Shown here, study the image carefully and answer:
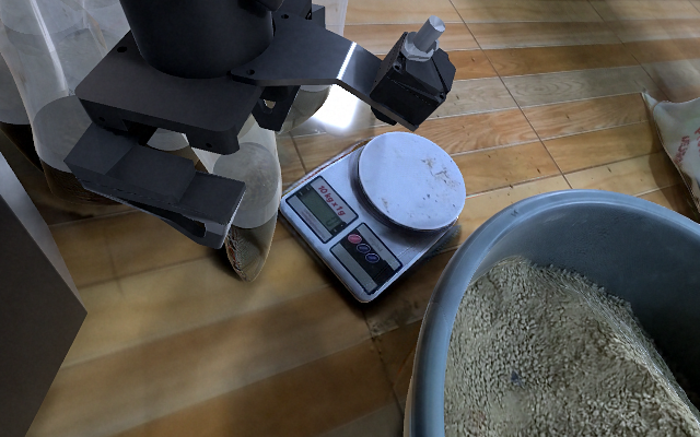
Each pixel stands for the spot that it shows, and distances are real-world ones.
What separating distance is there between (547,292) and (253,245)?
0.973 ft

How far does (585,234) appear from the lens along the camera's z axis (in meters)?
0.434

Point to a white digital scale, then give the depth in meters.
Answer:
(372, 195), 0.487 meters

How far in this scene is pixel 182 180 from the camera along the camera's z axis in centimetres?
17.5

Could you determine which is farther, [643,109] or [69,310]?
[643,109]

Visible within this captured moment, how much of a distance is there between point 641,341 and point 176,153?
522 millimetres

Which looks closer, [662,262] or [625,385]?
[625,385]

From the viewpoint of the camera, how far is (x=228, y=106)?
167mm

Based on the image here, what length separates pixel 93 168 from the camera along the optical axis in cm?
17.0

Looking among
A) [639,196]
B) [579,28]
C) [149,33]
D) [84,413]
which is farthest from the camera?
[579,28]

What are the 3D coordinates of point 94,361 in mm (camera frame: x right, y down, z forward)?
(-216, 121, 371)

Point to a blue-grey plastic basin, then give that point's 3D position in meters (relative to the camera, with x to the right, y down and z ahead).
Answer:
(598, 247), at (0.255, 0.030, 0.449)

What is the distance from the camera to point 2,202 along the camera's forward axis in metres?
0.197

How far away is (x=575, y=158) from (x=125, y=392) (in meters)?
0.675

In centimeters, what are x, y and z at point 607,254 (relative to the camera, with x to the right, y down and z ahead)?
(26.7, 3.7, 45.4)

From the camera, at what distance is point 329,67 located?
0.178 meters

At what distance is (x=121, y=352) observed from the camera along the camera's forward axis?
380 mm

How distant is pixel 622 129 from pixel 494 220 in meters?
0.572

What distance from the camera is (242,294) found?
434mm
